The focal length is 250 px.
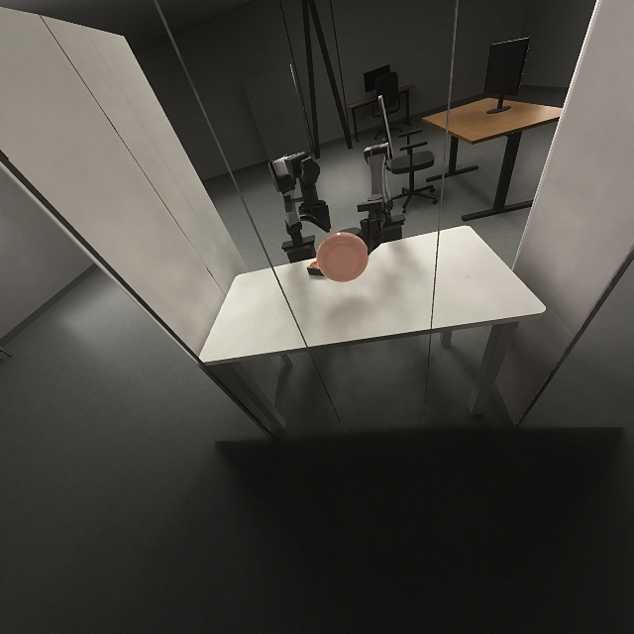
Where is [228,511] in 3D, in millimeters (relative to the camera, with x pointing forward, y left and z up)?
(1257, 444, -975)

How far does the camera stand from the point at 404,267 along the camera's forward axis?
1.062 metres

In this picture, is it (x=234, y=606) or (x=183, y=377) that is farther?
(x=183, y=377)

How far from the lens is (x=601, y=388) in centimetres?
121.6

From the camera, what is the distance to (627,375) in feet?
4.023

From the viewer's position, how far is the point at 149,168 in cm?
91.3

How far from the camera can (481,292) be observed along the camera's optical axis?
0.857m

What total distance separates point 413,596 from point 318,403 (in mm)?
868

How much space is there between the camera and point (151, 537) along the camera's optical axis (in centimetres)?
126.5

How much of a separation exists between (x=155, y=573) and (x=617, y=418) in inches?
87.08

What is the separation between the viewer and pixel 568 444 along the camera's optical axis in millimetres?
1101

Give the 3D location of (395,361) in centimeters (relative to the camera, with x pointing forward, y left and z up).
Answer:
(161.8, -50.8, -28.4)

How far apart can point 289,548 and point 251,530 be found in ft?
0.680

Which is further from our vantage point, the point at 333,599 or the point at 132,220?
the point at 333,599

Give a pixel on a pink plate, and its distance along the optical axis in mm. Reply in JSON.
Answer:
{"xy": [339, 251], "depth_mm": 908}

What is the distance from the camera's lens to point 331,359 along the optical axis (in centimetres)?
176.3

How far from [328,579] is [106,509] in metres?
1.310

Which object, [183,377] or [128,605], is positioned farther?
[183,377]
